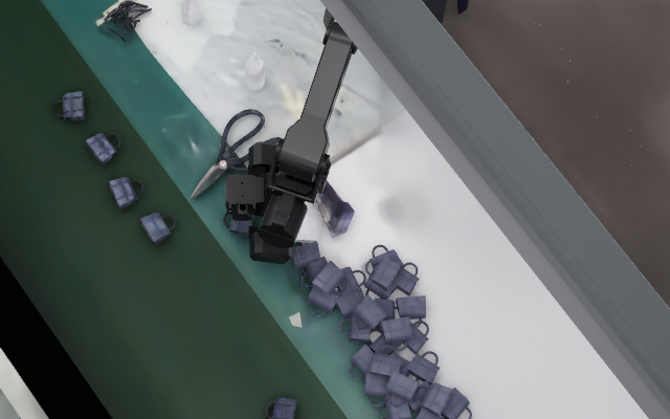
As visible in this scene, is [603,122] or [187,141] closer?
[187,141]

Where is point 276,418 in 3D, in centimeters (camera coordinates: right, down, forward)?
(-8.8, 31.5, 301.2)

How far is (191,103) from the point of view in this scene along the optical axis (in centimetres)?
321.8

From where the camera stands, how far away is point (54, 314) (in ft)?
10.089

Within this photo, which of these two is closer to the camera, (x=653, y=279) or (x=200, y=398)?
(x=200, y=398)

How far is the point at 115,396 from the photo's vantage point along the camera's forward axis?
3031 millimetres

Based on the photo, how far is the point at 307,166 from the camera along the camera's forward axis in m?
2.884

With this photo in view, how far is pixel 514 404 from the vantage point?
305.3 centimetres

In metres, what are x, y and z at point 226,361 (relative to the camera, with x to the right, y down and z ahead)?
(-0.166, 0.233, 3.059)

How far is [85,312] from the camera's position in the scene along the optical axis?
3079 millimetres

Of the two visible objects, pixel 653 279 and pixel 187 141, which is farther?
pixel 653 279

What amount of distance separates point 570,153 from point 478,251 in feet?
3.099

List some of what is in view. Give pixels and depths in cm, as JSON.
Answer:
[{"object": "purse", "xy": [154, 233], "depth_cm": 311.4}, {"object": "white bottle", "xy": [255, 65], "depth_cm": 316.1}, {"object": "black-handled scissors", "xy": [223, 157], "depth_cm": 317.3}]

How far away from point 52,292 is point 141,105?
345 millimetres

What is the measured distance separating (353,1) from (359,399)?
1.329 meters

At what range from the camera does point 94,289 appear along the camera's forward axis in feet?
10.148

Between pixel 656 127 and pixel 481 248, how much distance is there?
3.414 feet

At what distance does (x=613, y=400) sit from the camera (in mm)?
3063
